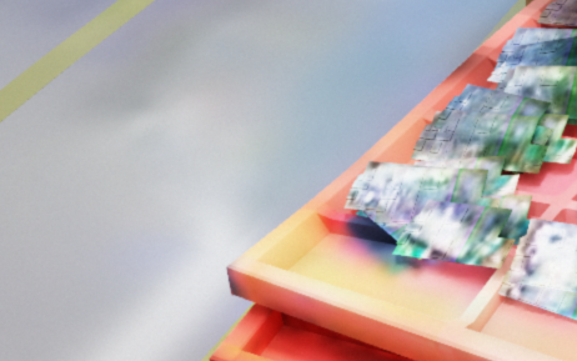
| farther one between point column 563, row 319 and point column 279, row 101 | point column 279, row 101 |
| nearer item, the circuit boards at column 471, row 140 vs point column 147, row 180 | the circuit boards at column 471, row 140 |
| point column 103, row 269 camera range | 2.56 m |
| point column 470, row 83 depth (from camera) | 1.40 m |
| lens-to-point column 91, row 211 distance | 2.70 m |
| camera depth of point column 249, row 71 | 3.05 m |
| 3D dist the circuit boards at column 471, row 140 to point column 563, row 319 | 0.21 m |
